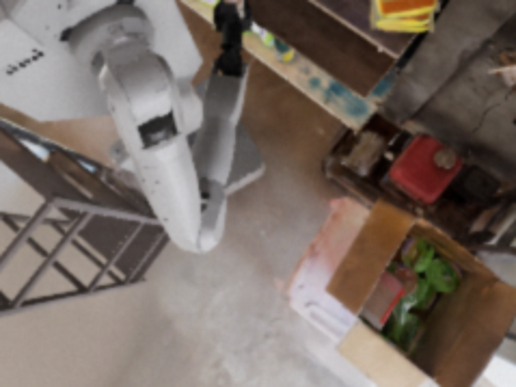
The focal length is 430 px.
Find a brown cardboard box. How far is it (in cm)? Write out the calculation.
Location: (447, 338)
Edges: (366, 376), (459, 245)
Size in the image = sqrt((459 - 366)^2 + (376 - 245)^2) = 161 px
Physical size ≈ 48.6 cm
Distance from the camera = focal length * physical size / size in the image = 430 * 48.6 / 161 = 129.8 cm
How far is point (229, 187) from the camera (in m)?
1.910
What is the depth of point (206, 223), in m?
1.002
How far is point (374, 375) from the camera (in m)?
1.287
